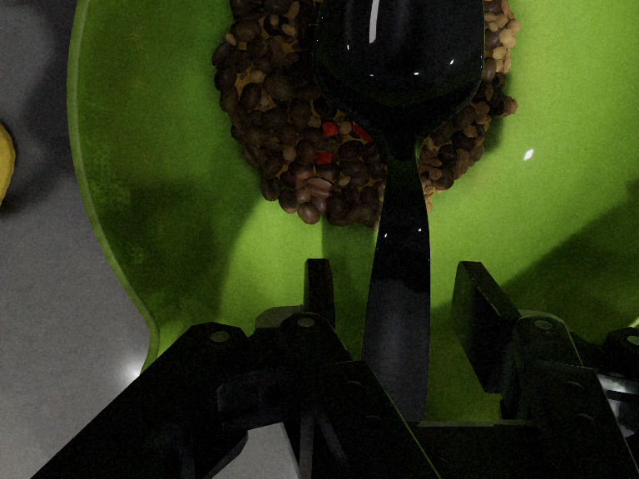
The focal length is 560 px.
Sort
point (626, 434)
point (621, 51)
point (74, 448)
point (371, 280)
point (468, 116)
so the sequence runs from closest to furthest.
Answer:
point (74, 448) < point (626, 434) < point (371, 280) < point (621, 51) < point (468, 116)

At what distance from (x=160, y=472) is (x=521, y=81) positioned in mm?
194

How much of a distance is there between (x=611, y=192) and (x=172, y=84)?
0.16 metres

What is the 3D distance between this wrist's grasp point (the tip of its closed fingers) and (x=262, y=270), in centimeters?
6.5

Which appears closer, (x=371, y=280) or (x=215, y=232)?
(x=371, y=280)

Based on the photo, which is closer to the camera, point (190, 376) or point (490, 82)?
point (190, 376)

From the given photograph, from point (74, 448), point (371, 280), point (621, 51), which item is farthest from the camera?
point (621, 51)

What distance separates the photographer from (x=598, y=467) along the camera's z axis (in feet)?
0.26

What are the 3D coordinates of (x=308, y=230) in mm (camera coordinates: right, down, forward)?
(-5, -4, 234)

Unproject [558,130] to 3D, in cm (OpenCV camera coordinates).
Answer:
(9.2, -4.2, 21.7)

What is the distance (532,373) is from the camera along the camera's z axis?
4.07 inches

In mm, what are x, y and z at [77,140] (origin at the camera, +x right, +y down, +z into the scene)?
(-61, -25, 143)

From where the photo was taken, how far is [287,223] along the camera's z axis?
0.758 feet

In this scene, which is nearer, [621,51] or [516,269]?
[621,51]

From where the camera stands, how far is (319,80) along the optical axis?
18.8 cm

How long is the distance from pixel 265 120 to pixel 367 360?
0.10 meters

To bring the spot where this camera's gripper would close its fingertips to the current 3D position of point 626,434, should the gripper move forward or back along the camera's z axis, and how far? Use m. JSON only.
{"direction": "back", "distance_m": 0.050}

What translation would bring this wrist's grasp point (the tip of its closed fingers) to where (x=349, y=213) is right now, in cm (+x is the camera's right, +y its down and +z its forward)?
(-0.9, -2.5, 5.9)

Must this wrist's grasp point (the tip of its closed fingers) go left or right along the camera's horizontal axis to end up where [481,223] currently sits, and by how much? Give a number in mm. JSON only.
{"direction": "right", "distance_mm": 46}

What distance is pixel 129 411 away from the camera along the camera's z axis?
0.308ft

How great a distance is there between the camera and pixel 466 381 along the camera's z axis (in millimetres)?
199

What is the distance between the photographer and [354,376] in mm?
98

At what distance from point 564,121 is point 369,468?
17.9 cm

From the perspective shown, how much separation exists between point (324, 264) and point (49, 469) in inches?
3.69

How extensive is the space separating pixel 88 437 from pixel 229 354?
3.1 cm

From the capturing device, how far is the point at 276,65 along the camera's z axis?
0.20 meters

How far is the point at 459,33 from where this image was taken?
0.19 m
